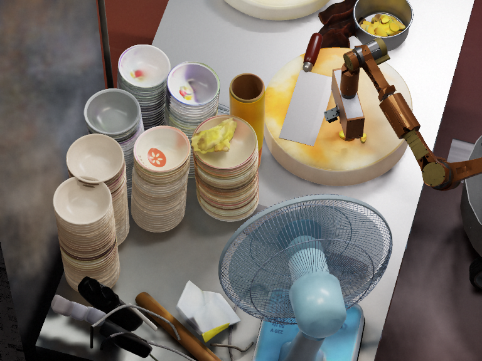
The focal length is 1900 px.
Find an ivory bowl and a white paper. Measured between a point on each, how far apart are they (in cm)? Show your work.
Ivory bowl: at (171, 143), depth ≈ 448.1 cm
White paper: at (192, 301), depth ≈ 446.2 cm
Offset in the image plane ≈ 37.6 cm
Depth offset = 448.1 - 446.2 = 1.9 cm
Distance = sqrt(offset in the image plane^2 + depth offset^2) = sqrt(37.6^2 + 1.9^2) = 37.6 cm
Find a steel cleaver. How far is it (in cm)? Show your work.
Position in the image: (312, 97)
Edge pixels: (295, 84), (330, 95)
Size in the image = sqrt((330 - 295)^2 + (95 - 84)^2) = 37 px
True size ≈ 9.1 cm
Distance = focal length * true size / size in the image = 1900 * 9.1 / 37 = 467.3 cm
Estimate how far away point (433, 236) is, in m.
5.601
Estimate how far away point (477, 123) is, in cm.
581.7
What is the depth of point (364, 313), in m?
4.538
